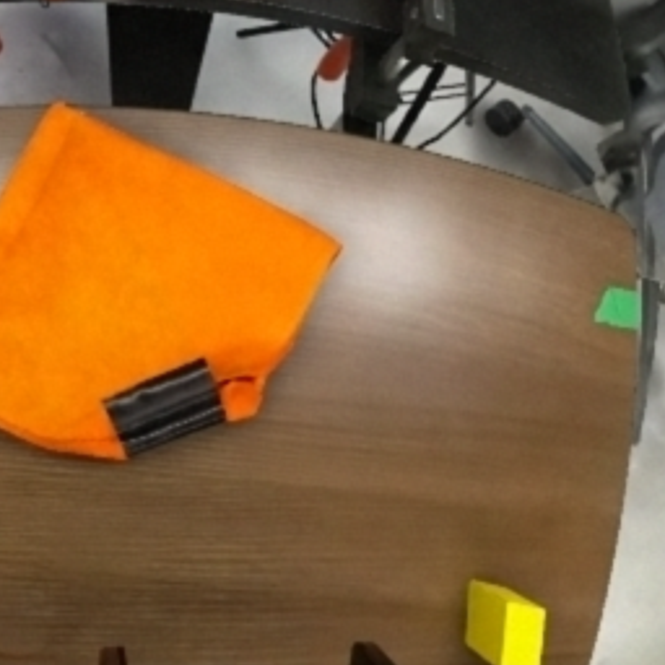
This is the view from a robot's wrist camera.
For the orange folded cloth at pixel (172, 268) versus the spot at pixel (377, 74), the deeper object is the spot at pixel (377, 74).
Measured from the camera, the yellow block at pixel (502, 632) is 29.0 cm away.
The spot at pixel (45, 650) sits 24.6 cm from the camera.
The range from the camera to the spot at pixel (341, 229) is 31.8 cm.
The camera is separated from the spot at pixel (406, 120) by 82.9 cm.
Between the spot at pixel (45, 650) and the yellow block at pixel (502, 632), the distance is 23.6 cm.
The Euclidean distance from the spot at pixel (377, 74) to the orange folded cloth at pixel (172, 268) measures 19.6 cm.
Measured from the camera, the spot at pixel (123, 364) is 25.5 cm away.
